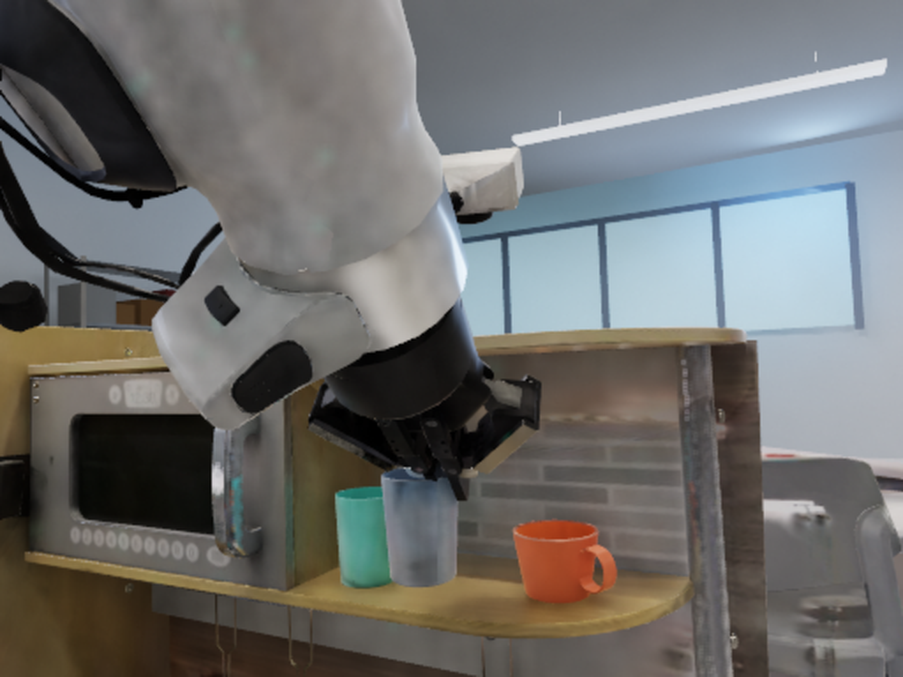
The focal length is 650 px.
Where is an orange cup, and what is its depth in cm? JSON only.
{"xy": [542, 556], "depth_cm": 42.3}
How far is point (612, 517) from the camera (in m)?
0.50
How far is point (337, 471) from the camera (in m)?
0.53
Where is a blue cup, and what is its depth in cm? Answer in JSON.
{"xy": [413, 506], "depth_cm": 38.7}
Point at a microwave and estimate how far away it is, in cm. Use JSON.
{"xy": [186, 478], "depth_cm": 53.4}
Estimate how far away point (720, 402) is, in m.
0.49
